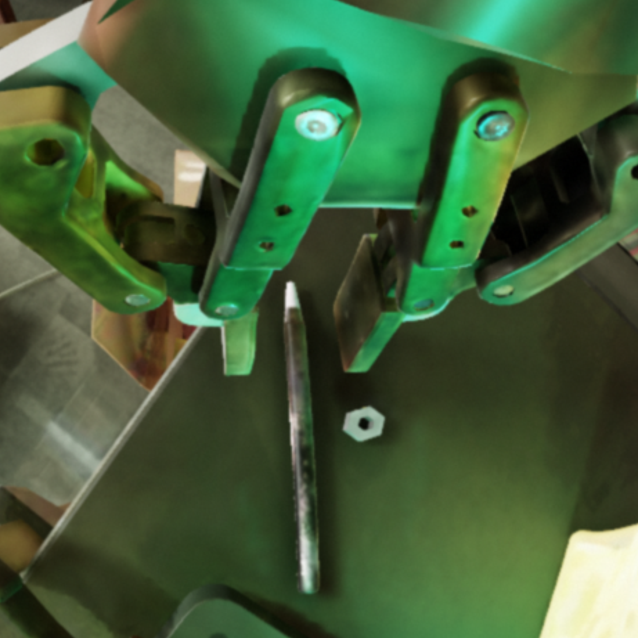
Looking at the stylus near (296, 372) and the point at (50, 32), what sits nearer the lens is the point at (50, 32).
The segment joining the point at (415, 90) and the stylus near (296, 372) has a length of 0.112 meters.
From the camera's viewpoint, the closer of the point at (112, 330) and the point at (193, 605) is the point at (193, 605).
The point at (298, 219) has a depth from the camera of 0.093 meters.
